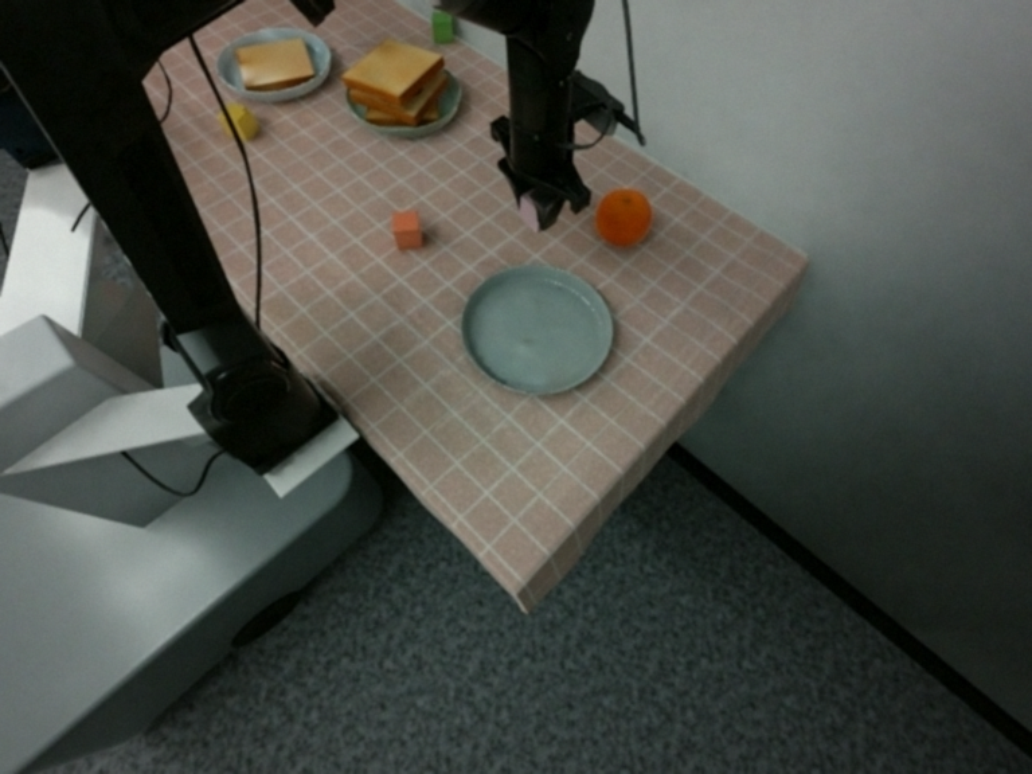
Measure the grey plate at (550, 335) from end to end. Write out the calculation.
True span ≈ 17.8 cm
Edge pixels: (486, 279), (585, 378)
Apparent span = sqrt((585 - 486)^2 + (378 - 279)^2) = 140 px
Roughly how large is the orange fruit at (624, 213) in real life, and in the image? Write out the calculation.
True span ≈ 7.4 cm
Edge pixels: (624, 188), (624, 246)
Apparent span = 246 - 188 = 58 px
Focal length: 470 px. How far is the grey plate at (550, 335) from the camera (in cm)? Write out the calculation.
Distance from the camera = focal length * true span / apparent span = 470 * 17.8 / 140 = 59.8 cm
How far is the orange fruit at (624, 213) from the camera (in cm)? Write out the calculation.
Distance from the camera = focal length * true span / apparent span = 470 * 7.4 / 58 = 60.0 cm
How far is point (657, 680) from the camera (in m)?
1.06
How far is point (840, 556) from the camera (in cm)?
105.7
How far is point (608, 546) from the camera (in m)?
1.18
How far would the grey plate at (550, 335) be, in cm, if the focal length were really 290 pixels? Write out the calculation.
Distance from the camera = focal length * true span / apparent span = 290 * 17.8 / 140 = 36.9 cm
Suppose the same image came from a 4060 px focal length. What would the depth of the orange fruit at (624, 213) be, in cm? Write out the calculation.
Distance from the camera = focal length * true span / apparent span = 4060 * 7.4 / 58 = 518.0 cm
